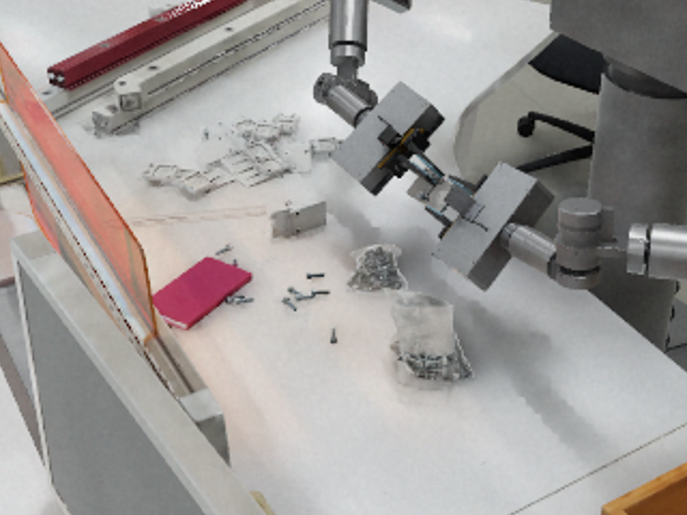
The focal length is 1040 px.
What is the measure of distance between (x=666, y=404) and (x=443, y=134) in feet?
2.477

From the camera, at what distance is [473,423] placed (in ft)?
4.203

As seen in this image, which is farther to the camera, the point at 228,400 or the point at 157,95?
the point at 157,95

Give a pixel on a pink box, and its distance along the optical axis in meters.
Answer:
(215, 277), 1.519 meters

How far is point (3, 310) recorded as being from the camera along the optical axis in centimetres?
149.2

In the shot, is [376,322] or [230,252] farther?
[230,252]

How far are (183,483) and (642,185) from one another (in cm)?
85.3

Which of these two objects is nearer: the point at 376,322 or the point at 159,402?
the point at 159,402

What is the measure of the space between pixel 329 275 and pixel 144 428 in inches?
28.15

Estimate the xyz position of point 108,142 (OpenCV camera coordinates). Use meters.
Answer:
(-0.395, -0.199, 1.866)

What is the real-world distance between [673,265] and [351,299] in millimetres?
516

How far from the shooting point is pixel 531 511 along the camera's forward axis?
3.825 feet

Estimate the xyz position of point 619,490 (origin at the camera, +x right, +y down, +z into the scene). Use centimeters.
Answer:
(31.5, 26.9, 118.3)

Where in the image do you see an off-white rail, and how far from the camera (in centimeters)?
(134, 84), 187.7 centimeters

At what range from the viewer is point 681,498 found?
102.8 cm

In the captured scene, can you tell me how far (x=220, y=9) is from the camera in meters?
2.244

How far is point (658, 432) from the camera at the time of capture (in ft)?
4.111

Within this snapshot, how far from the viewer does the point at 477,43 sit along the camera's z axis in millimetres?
2212

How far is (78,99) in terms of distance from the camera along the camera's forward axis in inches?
77.89
